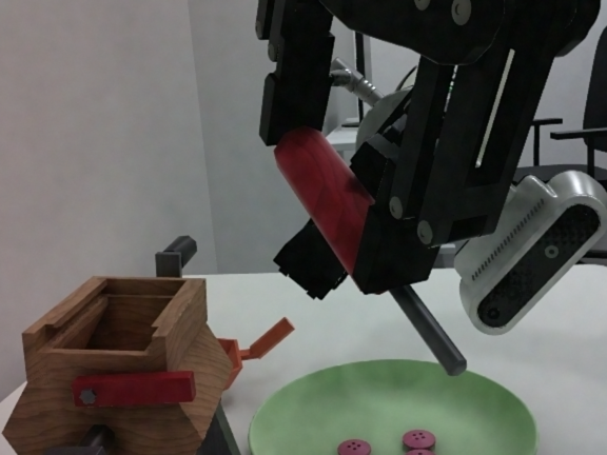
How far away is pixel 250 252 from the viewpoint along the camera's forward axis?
1479mm

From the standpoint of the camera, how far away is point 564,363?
0.561 metres

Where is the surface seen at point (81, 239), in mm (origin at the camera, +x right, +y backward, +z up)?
(-247, -732, -13)

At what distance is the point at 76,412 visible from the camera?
27.6 centimetres

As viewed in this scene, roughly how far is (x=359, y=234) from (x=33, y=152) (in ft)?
1.865

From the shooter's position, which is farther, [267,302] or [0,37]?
[267,302]

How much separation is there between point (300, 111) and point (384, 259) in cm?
6.0

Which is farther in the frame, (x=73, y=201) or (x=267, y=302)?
(x=267, y=302)

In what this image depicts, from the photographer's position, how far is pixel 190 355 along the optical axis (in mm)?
304

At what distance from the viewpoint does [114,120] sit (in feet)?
2.701

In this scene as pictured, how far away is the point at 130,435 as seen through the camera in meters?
0.277

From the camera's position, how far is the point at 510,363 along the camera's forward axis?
0.569 metres

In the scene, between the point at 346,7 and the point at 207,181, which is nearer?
the point at 346,7

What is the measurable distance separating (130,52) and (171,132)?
16.7 cm

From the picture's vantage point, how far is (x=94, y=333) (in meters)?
0.342

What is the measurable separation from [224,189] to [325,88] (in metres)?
1.130

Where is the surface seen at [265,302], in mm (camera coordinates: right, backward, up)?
(-45, -770, -89)
